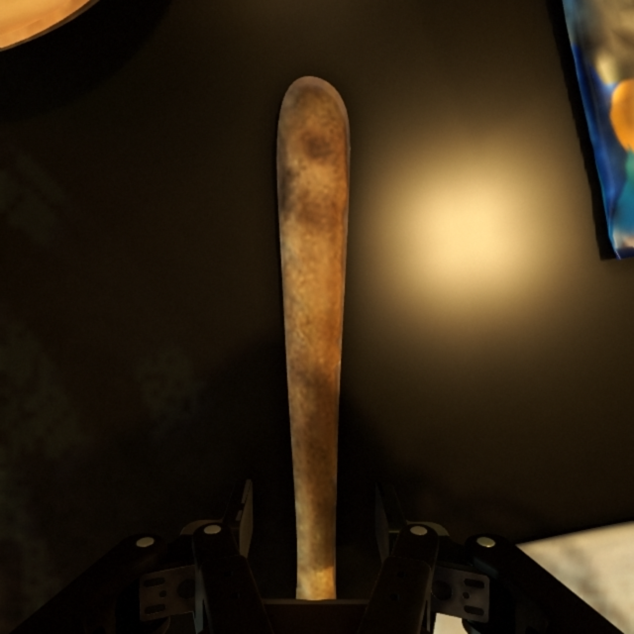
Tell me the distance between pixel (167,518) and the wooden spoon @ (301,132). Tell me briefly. My estimate is 6.4 in.
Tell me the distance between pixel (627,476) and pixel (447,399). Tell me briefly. My estimate is 3.1 in.
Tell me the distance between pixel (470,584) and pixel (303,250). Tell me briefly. My estimate is 4.7 in.
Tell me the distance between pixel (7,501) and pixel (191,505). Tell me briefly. My estimate is 3.0 in.
